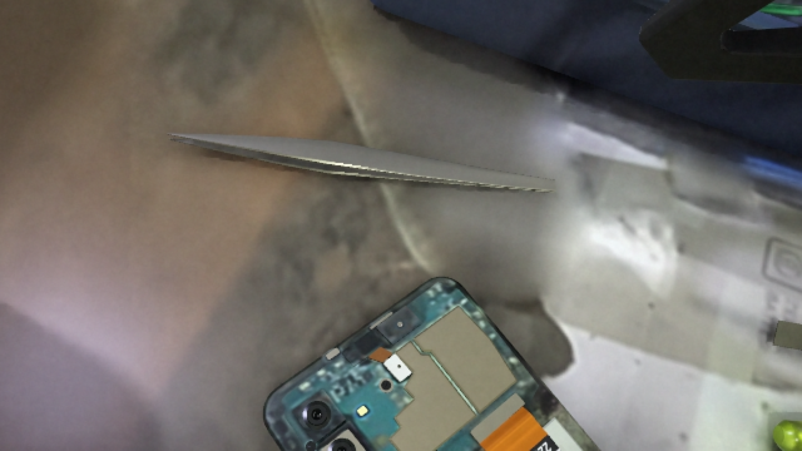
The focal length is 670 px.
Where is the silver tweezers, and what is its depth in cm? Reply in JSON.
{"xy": [273, 149], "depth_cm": 22.7}
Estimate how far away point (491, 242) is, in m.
0.230
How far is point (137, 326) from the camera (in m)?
0.206
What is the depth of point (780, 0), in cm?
29.1
